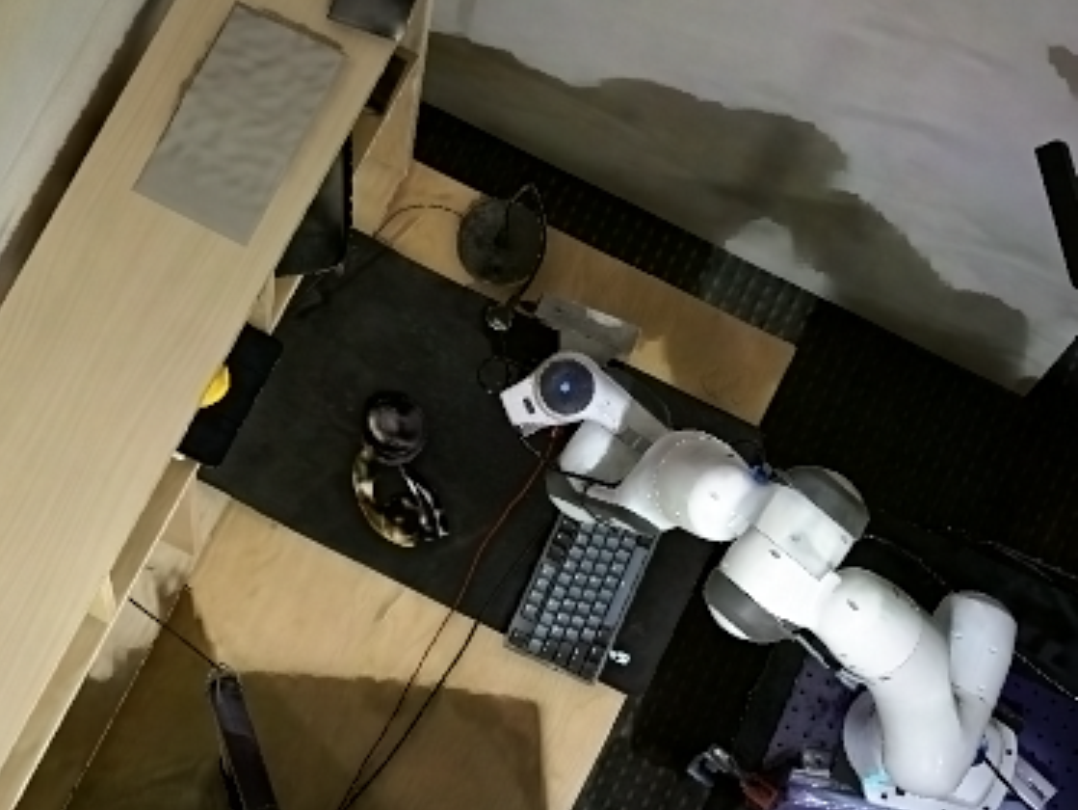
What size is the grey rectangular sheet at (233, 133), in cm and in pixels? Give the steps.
Physical size ≈ 25.1 cm
Edges: (188, 219), (291, 27)
Apparent size = √((291 − 188)² + (219 − 27)²) = 218 px
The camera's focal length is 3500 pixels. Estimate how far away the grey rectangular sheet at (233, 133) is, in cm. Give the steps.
Depth = focal length × physical size / apparent size = 3500 × 25.1 / 218 = 403.0 cm
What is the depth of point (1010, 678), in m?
4.594
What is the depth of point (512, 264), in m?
4.692
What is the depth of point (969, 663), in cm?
414.7
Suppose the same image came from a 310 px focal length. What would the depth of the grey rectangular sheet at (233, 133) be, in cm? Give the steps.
Depth = focal length × physical size / apparent size = 310 × 25.1 / 218 = 35.7 cm
